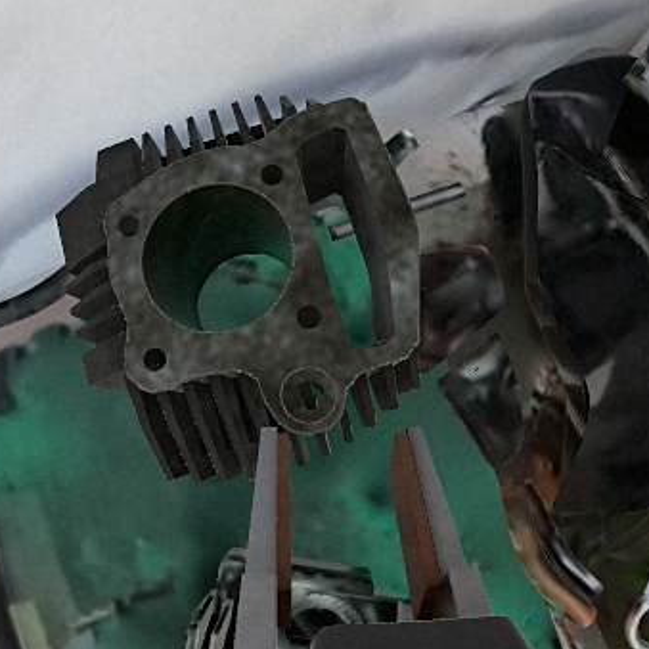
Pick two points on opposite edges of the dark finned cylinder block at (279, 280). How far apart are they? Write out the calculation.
Actual size ≈ 13.2 cm
Edge pixels: (74, 334), (419, 244)
Size in pixels = √((419 − 74)² + (334 − 244)²) = 357 px
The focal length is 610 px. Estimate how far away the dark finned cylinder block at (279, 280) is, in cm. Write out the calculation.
Distance = focal length × actual size / size in pixels = 610 × 13.2 / 357 = 22.6 cm
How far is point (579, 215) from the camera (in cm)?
25.9
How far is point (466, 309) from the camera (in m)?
0.28
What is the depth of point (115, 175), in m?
0.22
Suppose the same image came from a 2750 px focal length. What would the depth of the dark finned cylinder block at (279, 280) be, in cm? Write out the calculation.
Distance = focal length × actual size / size in pixels = 2750 × 13.2 / 357 = 101.7 cm
